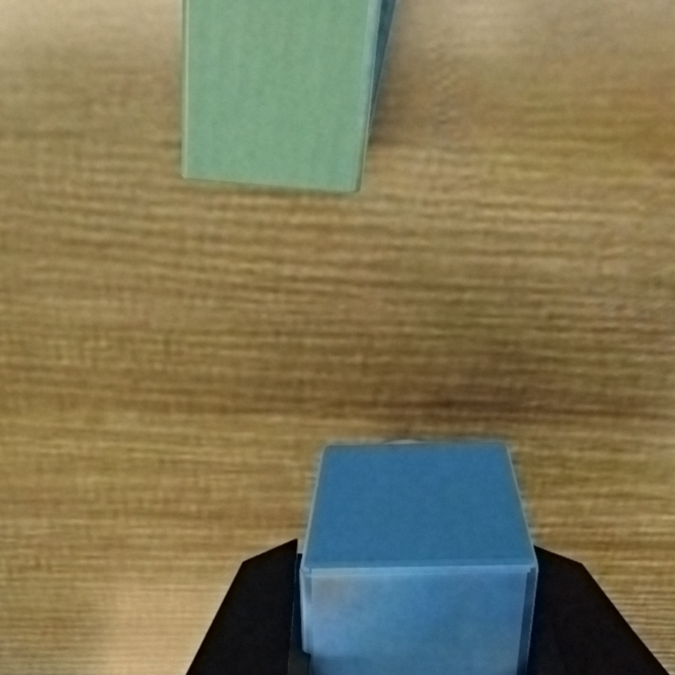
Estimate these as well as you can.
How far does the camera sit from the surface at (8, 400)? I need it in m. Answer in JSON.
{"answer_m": 0.212}
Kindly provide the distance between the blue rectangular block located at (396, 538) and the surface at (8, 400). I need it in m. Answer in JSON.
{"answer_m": 0.155}
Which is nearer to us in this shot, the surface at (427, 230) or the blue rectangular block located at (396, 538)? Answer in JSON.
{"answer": "blue rectangular block located at (396, 538)"}
